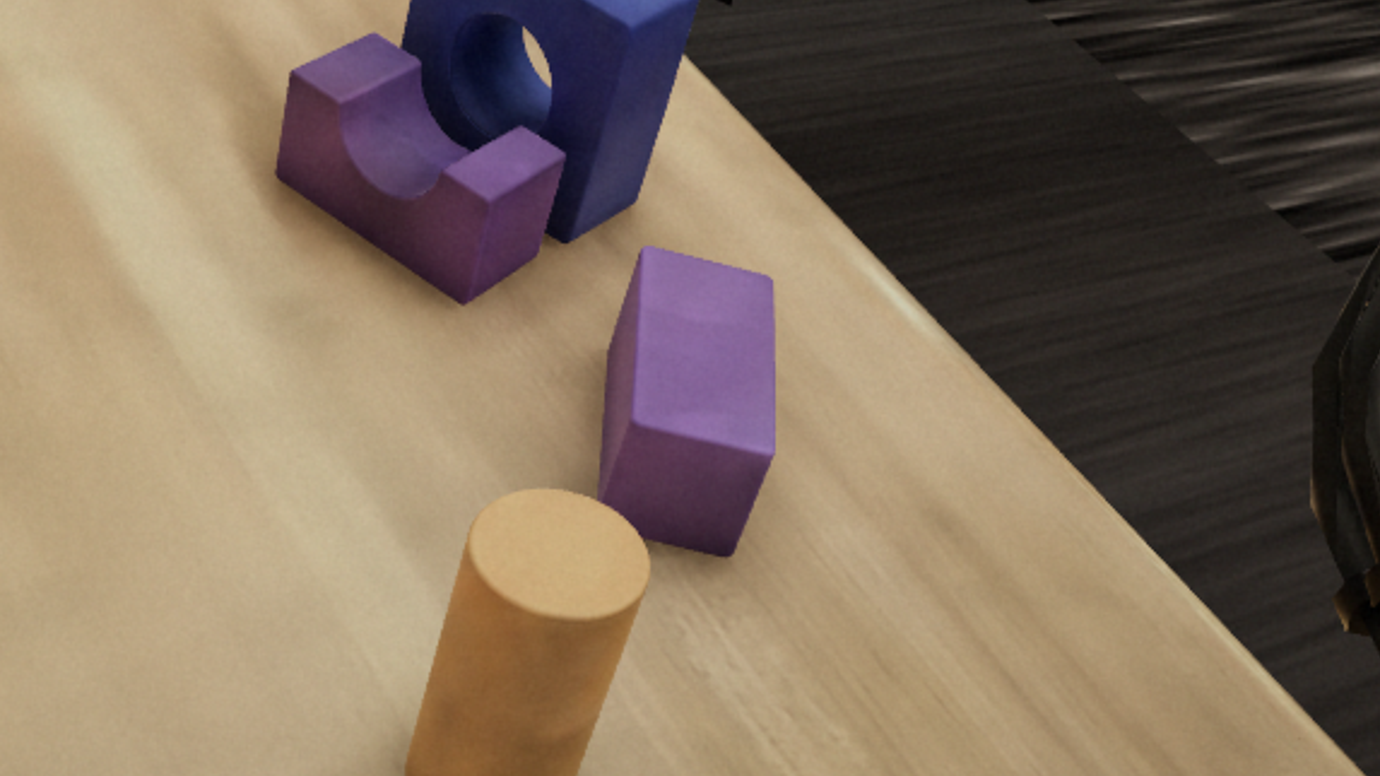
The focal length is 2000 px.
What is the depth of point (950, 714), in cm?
50.8
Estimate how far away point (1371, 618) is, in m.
0.252
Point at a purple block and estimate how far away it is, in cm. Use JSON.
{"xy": [697, 321], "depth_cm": 53.4}
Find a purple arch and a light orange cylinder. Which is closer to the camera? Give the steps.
Purple arch: pixel (398, 174), depth ≈ 58.5 cm
Light orange cylinder: pixel (519, 765), depth ≈ 42.8 cm
Compare the depths: 42.8 < 58.5
Closer to the camera: light orange cylinder
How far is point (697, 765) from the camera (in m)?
0.479
